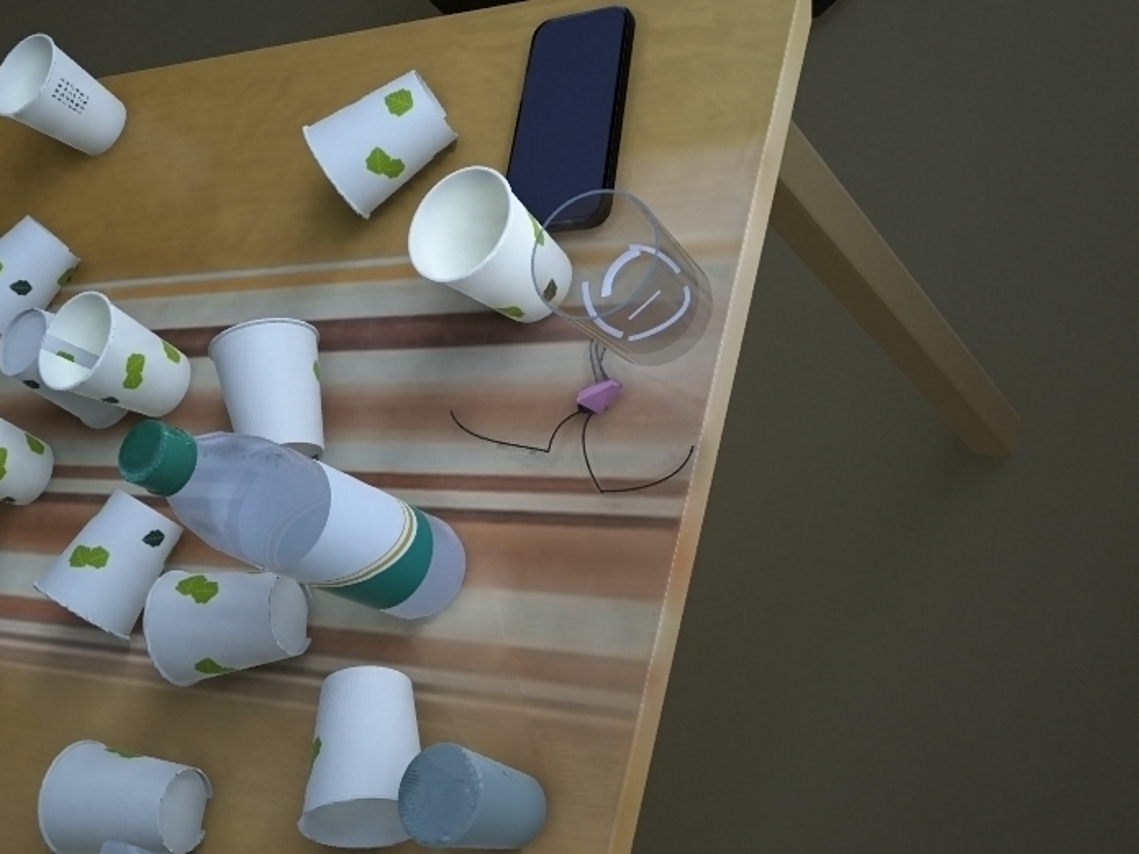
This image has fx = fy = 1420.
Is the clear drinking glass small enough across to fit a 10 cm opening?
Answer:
yes
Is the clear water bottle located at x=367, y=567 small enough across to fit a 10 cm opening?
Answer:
yes
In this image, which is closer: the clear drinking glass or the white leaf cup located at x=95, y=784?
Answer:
the clear drinking glass
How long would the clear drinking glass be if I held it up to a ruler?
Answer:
approximately 10.7 cm
